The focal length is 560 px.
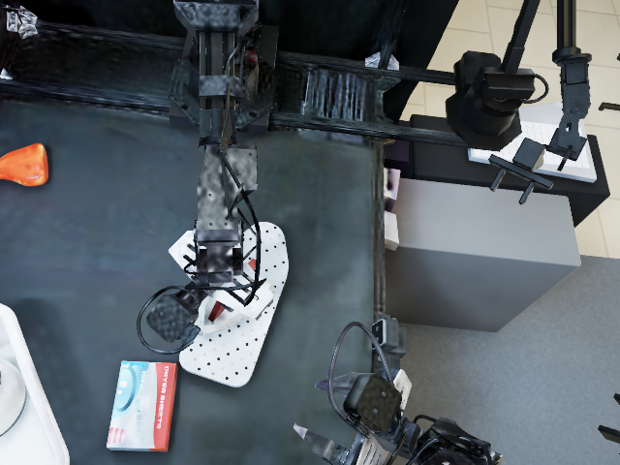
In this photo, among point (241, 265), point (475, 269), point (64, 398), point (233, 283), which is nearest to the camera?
point (241, 265)

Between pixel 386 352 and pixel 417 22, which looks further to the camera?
pixel 417 22

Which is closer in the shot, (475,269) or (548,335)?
(475,269)

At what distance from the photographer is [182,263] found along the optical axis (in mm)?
733

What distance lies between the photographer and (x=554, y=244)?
133.8 centimetres

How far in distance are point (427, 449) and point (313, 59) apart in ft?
2.726

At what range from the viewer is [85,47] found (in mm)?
1140

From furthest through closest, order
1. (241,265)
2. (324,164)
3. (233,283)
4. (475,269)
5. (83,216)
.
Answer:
1. (475,269)
2. (324,164)
3. (83,216)
4. (233,283)
5. (241,265)

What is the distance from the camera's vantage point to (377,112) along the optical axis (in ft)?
3.732

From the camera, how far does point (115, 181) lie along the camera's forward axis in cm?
99.6

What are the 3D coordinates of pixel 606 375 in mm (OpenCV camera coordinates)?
(922, 444, 1727)

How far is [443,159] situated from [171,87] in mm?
712

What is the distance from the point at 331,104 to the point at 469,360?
97.0 centimetres

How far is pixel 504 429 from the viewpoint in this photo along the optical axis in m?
1.613

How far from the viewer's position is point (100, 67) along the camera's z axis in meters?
1.120

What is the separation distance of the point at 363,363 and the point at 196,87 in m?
0.580

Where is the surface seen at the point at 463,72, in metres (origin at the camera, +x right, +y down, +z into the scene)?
(0.320, -0.334, 1.160)

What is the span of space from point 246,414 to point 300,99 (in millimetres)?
628

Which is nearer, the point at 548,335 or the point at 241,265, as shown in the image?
the point at 241,265

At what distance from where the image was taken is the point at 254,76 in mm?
1021

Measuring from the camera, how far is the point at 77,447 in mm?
784

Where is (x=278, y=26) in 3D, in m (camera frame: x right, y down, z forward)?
(-0.067, -0.435, 1.176)

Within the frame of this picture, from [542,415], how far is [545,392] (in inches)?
2.73
